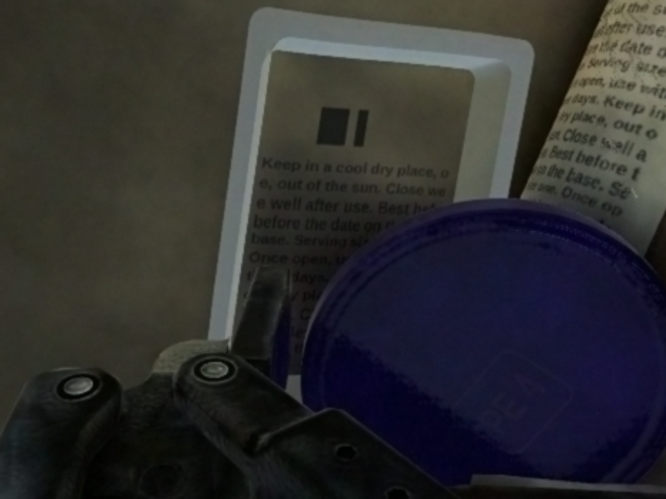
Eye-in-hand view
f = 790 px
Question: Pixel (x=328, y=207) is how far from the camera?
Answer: 19.3 cm

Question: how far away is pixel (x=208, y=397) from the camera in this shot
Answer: 10.7 cm

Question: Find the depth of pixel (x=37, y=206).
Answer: 16.8 cm

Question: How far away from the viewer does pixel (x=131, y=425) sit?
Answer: 11.0 cm

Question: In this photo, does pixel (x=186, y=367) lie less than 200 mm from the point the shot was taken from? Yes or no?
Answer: yes

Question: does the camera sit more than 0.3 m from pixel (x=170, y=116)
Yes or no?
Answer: no

